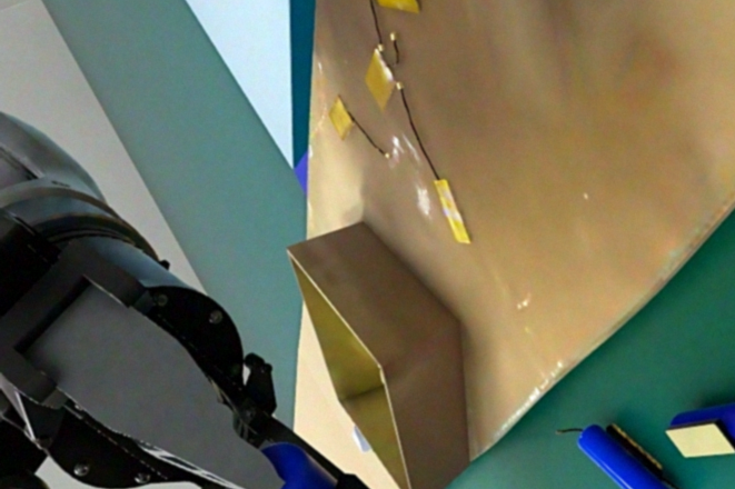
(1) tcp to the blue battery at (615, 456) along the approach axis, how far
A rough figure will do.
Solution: 36 centimetres or so.
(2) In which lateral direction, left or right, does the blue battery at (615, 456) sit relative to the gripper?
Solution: Right for the blue battery at (615, 456).
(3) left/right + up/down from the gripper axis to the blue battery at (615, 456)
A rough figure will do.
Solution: The gripper should go 11 centimetres right and 12 centimetres down.
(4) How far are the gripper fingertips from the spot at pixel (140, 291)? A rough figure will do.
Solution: Looks like 11 centimetres.
